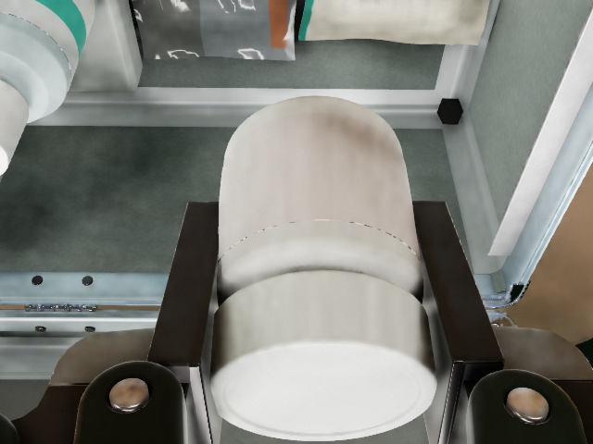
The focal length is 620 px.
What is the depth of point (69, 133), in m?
0.320
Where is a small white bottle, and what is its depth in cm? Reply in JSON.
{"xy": [308, 328], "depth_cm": 7.7}
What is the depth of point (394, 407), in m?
0.091
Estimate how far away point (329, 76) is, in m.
0.315
